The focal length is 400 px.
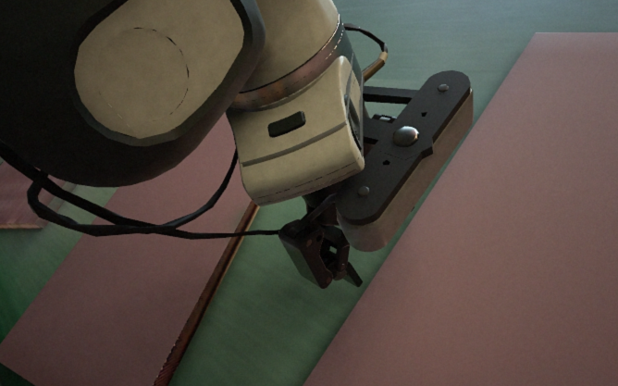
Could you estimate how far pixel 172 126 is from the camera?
15.6cm

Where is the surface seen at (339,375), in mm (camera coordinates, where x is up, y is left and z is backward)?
(-144, -24, -322)

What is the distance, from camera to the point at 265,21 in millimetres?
190

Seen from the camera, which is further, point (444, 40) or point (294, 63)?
point (444, 40)

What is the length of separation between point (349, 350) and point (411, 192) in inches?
6.63

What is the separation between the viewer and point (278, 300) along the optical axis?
1.370ft

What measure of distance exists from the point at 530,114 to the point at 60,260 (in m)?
0.694

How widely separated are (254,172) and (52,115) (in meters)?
0.097

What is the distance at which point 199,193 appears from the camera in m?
0.561

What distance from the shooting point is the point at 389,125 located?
0.775 feet

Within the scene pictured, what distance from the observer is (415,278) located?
1.130 feet

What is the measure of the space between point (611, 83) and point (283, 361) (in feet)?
1.317

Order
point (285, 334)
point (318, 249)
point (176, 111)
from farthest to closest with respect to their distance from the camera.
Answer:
point (285, 334) → point (318, 249) → point (176, 111)

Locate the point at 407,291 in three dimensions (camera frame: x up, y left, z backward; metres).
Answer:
(-0.082, -0.083, -0.341)

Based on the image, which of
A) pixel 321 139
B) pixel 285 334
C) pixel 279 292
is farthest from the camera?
pixel 279 292

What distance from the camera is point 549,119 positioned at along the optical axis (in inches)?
15.13

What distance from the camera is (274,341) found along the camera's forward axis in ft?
1.282

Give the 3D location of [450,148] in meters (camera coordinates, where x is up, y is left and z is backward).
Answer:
(0.027, -0.085, -0.244)

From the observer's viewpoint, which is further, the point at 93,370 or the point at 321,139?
the point at 93,370

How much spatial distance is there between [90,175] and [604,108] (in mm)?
417

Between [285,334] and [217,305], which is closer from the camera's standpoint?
[285,334]

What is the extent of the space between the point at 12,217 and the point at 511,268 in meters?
0.876

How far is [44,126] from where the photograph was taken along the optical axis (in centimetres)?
13.4
